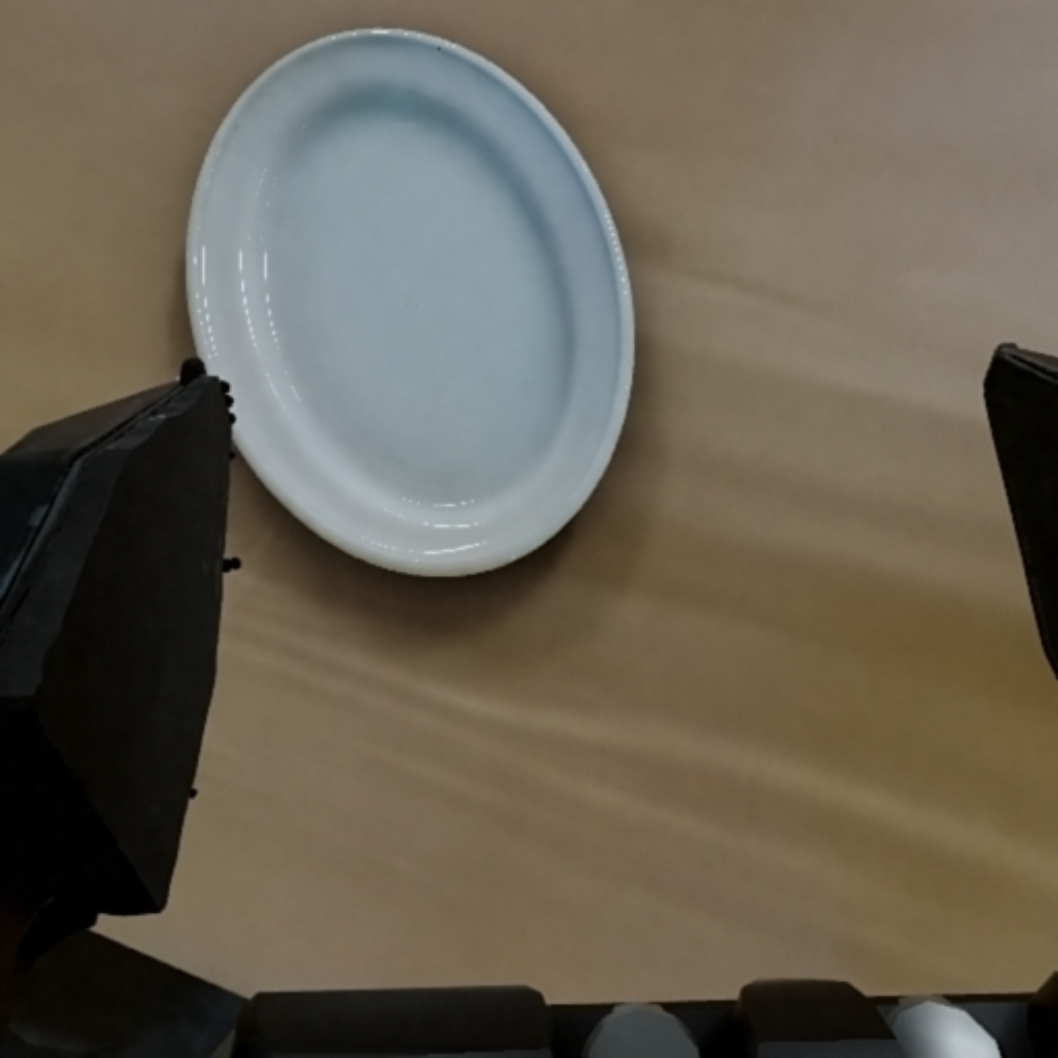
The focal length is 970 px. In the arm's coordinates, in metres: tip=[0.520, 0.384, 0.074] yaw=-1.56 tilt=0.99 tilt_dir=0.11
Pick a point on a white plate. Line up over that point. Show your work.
White plate: at (341, 207)
Where the gripper would land: (642, 599)
Error right in the image ≈ -0.088 m
Error up in the image ≈ 0.126 m
Image right, in the arm's axes = (cos(yaw), sin(yaw)) = (cos(-1.56), sin(-1.56)) = (0.011, -1.000)
Image up, in the arm's axes = (-sin(yaw), cos(yaw)) = (1.000, 0.011)
Move = error right * image right + error up * image up = -0.088 * (0.011, -1.000) + 0.126 * (1.000, 0.011) = (0.125, 0.089) m
Target = tip + move = (0.520, 0.384) + (0.125, 0.089) = (0.645, 0.473) m
Length of the move = sqrt(0.125^2 + 0.089^2) = 0.153 m
Lined up before moving (within 0.02 m)? 0.153 >= 0.02, so no
